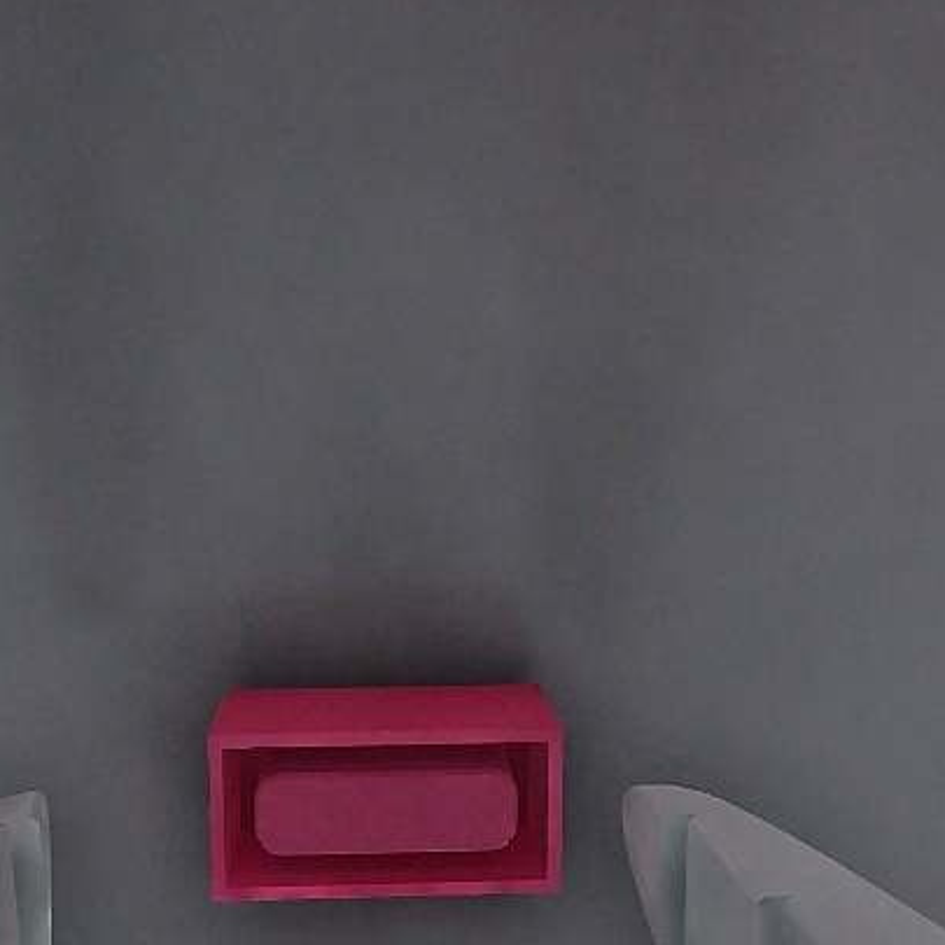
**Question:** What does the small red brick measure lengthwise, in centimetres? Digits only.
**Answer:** 3.2

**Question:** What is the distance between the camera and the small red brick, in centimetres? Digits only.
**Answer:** 6.9

